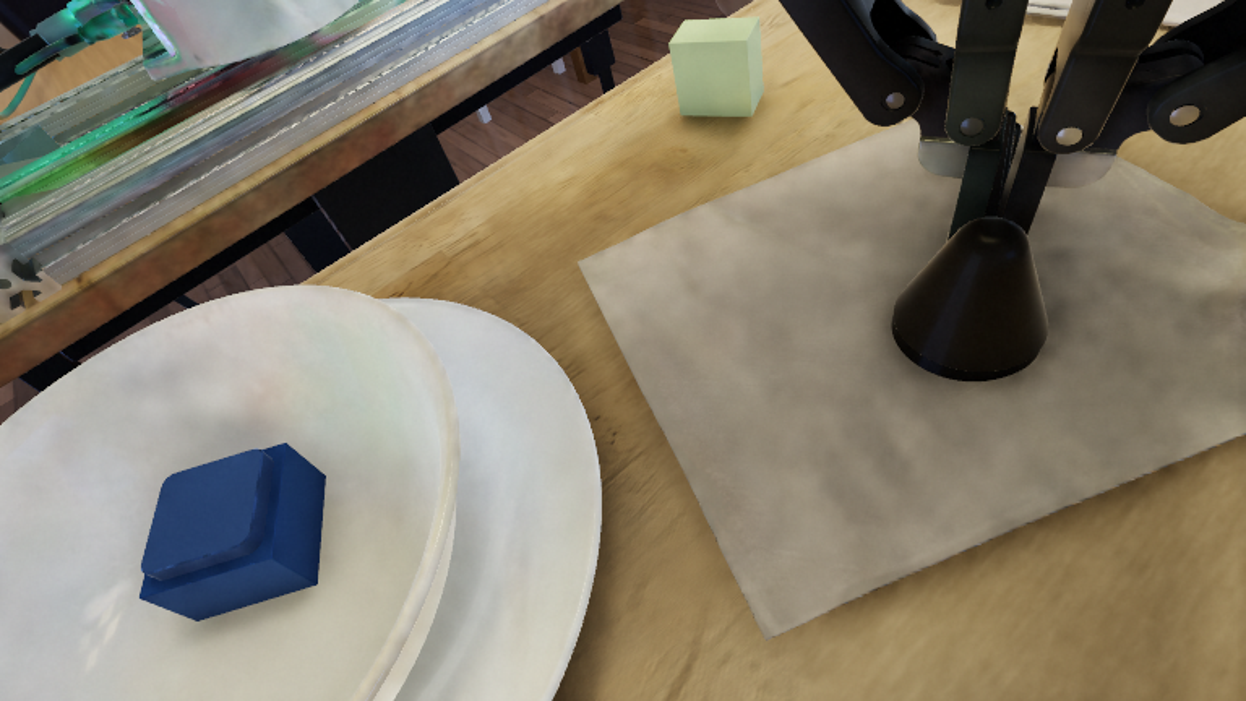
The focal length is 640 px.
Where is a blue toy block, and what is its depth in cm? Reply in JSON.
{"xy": [232, 533], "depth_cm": 14.6}
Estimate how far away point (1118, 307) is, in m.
0.17
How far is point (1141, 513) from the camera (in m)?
0.14
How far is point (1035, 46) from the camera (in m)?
0.25
